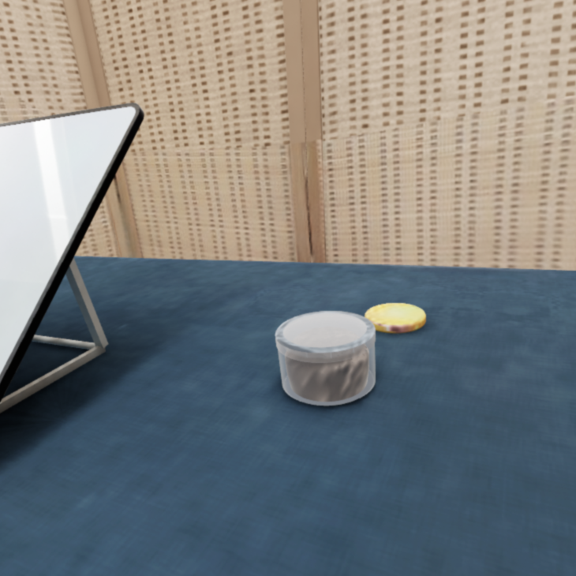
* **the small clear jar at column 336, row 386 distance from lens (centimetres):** 26.2
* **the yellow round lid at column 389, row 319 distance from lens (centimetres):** 36.1
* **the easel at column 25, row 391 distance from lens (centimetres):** 31.1
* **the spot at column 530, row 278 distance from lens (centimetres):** 44.4
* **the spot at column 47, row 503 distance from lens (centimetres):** 21.4
